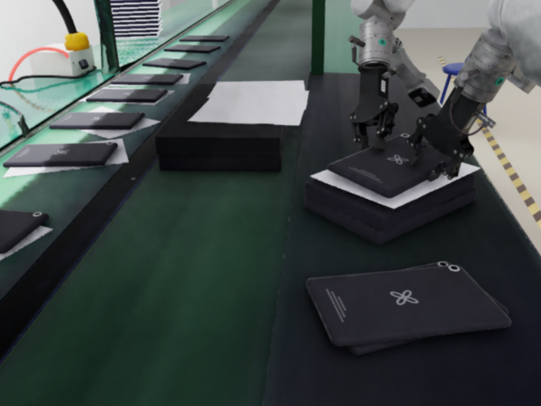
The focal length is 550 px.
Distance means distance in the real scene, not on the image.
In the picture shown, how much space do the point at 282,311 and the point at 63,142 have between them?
32.12 inches

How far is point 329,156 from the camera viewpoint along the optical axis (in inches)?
43.83

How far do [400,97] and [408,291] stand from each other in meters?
0.988

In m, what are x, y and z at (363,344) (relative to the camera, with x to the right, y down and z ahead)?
(0.098, 0.150, 0.583)

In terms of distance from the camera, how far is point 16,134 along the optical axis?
4.198 ft

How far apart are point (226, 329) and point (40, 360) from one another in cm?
20.5

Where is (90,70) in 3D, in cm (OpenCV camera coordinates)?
(-61.3, -45.1, 187.6)

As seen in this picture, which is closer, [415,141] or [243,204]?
[415,141]

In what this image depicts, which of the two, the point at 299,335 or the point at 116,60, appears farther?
the point at 116,60

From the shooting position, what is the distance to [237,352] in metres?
0.598

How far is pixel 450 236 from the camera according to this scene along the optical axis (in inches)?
32.41

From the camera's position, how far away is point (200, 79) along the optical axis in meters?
1.785

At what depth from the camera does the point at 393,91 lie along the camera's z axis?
1596mm

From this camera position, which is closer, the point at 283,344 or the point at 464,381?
the point at 464,381

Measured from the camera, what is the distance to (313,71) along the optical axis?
1.766 metres

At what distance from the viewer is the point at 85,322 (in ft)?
2.130

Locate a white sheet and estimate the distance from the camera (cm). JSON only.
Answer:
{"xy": [257, 115], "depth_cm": 115.3}

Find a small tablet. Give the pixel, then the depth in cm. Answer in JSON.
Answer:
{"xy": [414, 297], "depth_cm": 64.6}

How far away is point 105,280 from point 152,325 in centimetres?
12.8
